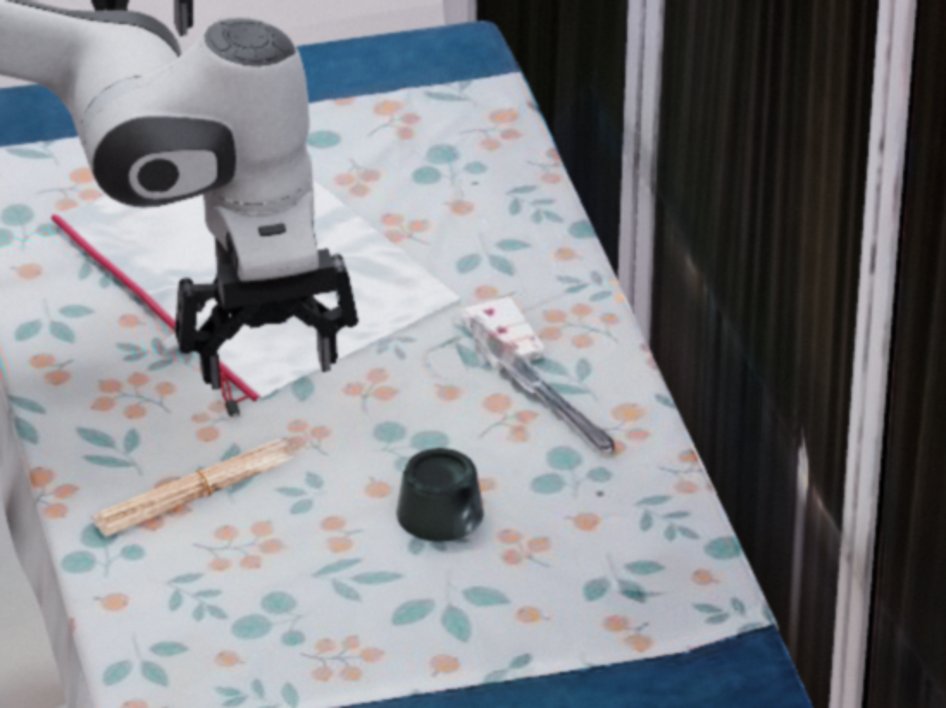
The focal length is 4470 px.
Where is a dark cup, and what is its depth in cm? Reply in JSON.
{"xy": [435, 498], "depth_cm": 390.6}
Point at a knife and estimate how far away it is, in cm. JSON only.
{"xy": [603, 441], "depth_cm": 401.6}
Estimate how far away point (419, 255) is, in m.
4.240
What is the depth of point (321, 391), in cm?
408.7
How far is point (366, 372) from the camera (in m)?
4.108
